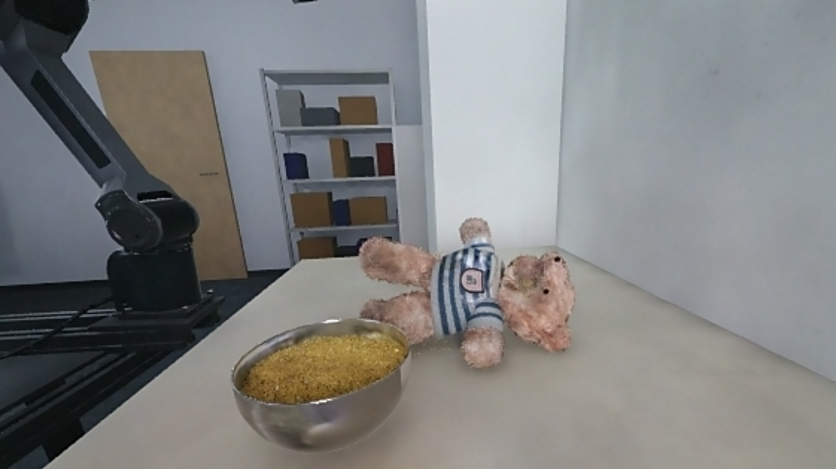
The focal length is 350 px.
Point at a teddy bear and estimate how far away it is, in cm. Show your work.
Pixel: (470, 282)
Endpoints: (400, 293), (575, 293)
Size in the image = 575 - 400 = 175 px
True size ≈ 21.3 cm
Distance = focal length * true size / size in the image = 350 * 21.3 / 175 = 42.6 cm
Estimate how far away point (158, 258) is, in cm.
46.9
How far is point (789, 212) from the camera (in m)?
0.38
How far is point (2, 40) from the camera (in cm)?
39.2
